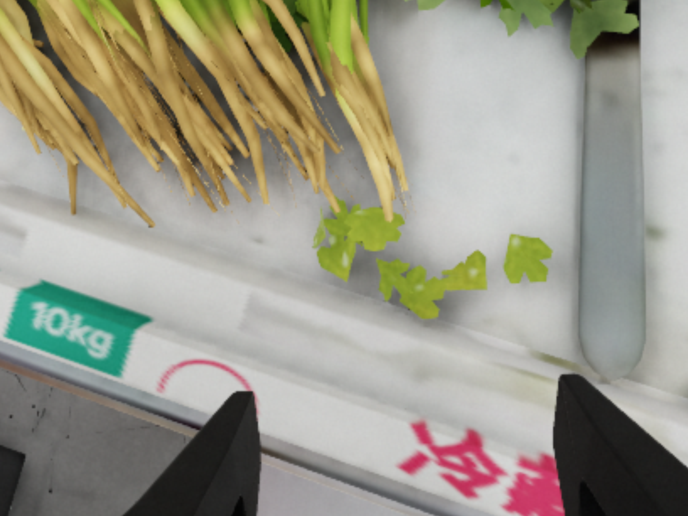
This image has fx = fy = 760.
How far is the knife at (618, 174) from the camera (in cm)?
20.5
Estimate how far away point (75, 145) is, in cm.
22.6
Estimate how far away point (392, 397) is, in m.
0.209
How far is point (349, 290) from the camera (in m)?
0.233
